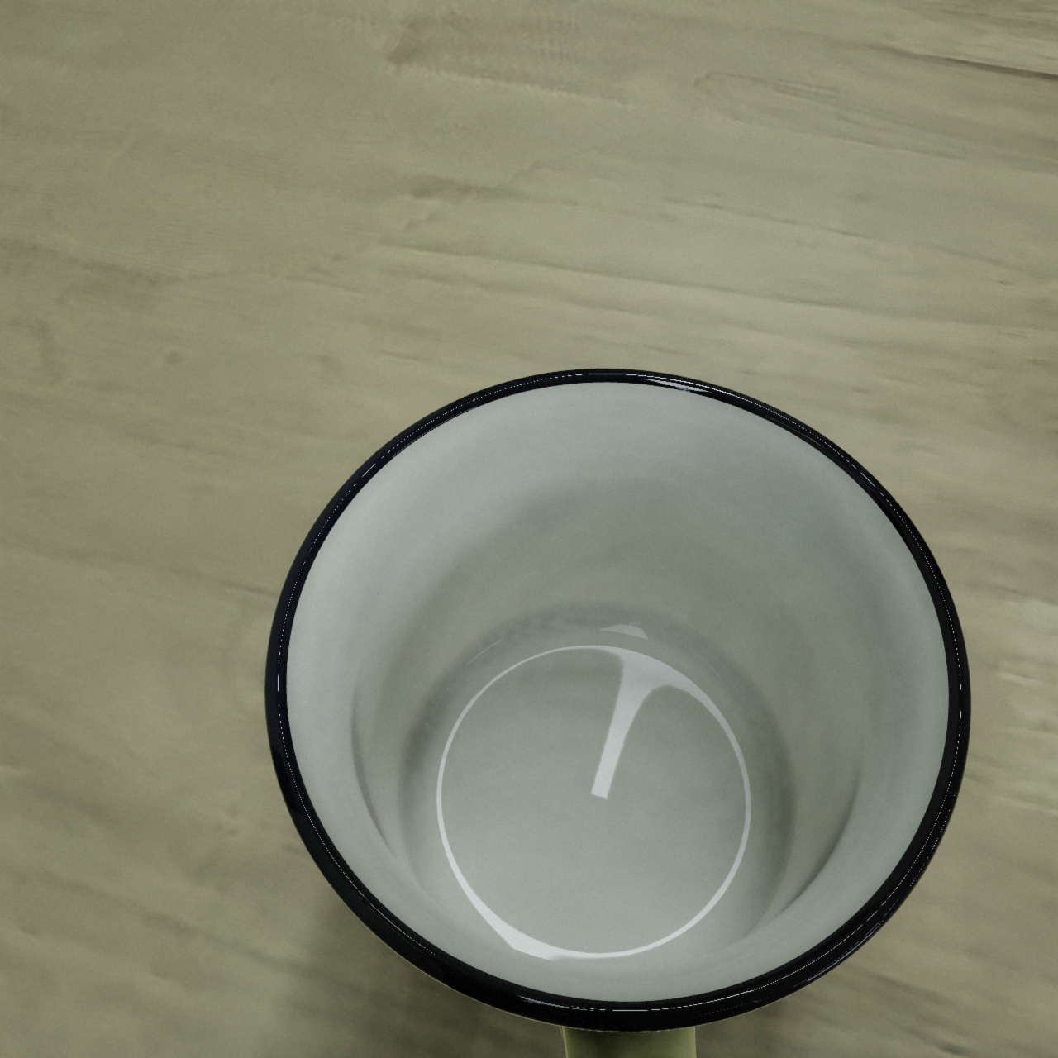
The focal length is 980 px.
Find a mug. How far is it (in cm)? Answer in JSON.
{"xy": [494, 745], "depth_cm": 20.4}
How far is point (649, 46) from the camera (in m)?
0.338
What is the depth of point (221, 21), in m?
0.350
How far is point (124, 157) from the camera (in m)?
0.315
